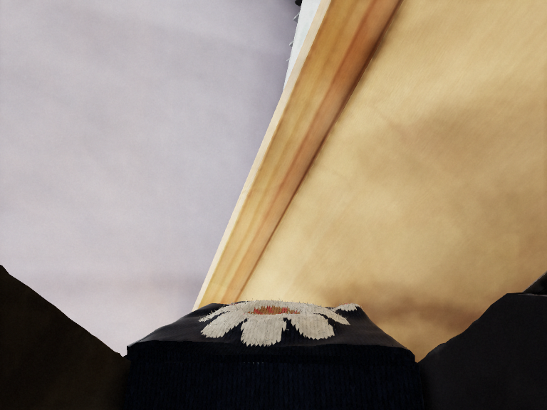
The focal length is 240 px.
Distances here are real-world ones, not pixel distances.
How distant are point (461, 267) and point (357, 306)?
0.05 meters

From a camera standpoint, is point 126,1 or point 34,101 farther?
point 126,1

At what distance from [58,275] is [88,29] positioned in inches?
11.12

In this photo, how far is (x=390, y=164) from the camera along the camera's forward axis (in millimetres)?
145

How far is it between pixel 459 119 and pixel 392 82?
5.6 centimetres

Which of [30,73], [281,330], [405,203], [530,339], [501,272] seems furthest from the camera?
[30,73]

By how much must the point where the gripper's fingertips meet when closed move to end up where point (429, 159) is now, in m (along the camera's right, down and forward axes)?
(0.085, -0.079, 0.052)

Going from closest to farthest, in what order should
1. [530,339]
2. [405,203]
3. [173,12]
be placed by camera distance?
[530,339] → [405,203] → [173,12]

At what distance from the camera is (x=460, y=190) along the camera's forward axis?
111mm

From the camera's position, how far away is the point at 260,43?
0.35 metres

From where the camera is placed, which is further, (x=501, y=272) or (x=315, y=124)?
(x=315, y=124)

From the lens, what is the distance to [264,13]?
0.35 metres

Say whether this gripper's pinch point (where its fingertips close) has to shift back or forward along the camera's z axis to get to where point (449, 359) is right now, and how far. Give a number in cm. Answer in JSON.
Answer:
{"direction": "back", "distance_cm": 3.0}

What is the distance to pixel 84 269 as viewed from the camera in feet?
0.95

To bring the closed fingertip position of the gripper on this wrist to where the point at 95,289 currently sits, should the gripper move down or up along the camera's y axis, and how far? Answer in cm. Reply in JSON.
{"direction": "down", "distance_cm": 5.2}

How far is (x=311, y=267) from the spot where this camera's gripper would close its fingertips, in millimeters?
125

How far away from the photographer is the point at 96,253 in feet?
0.96

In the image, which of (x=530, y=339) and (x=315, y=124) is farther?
(x=315, y=124)

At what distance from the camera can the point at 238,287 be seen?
29.2cm

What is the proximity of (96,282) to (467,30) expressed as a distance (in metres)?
0.41

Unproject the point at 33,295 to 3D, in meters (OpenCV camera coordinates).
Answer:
(-0.035, 0.013, 0.034)

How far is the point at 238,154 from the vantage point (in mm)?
356

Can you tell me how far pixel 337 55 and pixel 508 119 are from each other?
4.33 inches

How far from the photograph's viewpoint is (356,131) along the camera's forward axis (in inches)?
6.90

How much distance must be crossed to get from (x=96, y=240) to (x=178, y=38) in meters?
0.28

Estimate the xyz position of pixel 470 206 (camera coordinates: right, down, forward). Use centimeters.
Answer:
(8.9, 0.0, 10.6)

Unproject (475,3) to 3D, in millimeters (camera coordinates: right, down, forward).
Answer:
(102, -101, 119)
